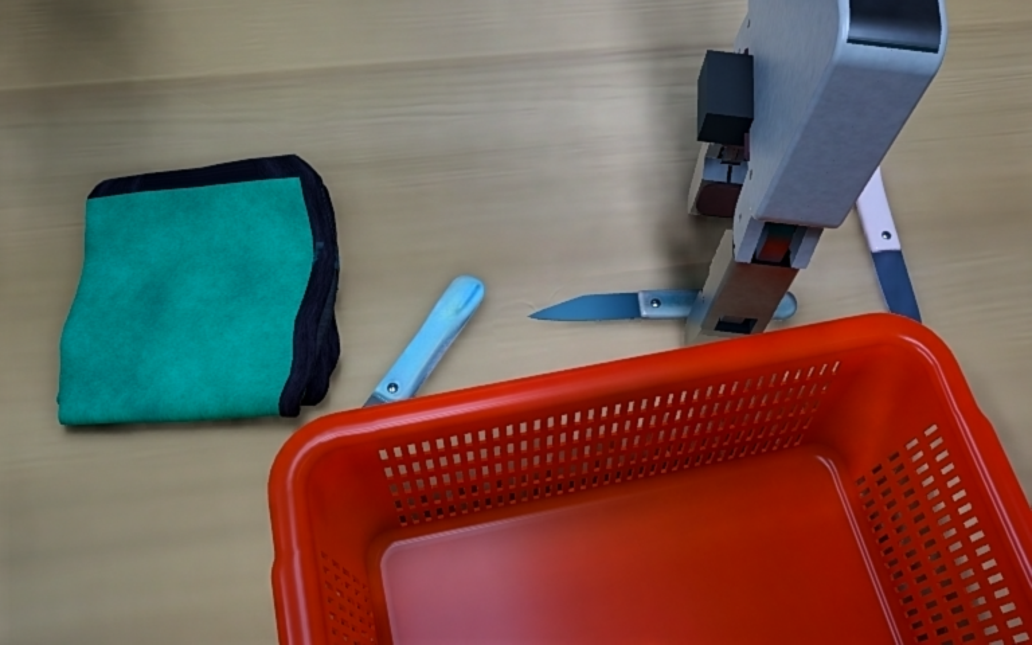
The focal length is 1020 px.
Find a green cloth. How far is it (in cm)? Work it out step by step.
Location: (214, 273)
Edge pixels: (76, 292), (338, 285)
Span in the image = √((338 − 76)² + (292 − 285)²) = 262 px
Physical span ≈ 15.7 cm
Depth = focal length × physical span / span in the image = 1020 × 15.7 / 262 = 61.1 cm
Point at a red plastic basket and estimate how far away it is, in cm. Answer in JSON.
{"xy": [684, 582], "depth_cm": 56.5}
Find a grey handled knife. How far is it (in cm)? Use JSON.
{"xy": [667, 305], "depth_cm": 63.8}
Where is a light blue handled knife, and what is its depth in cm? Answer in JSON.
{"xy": [427, 356], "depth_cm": 61.1}
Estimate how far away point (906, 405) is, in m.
0.54
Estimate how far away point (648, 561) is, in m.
0.57
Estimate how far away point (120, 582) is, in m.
0.55
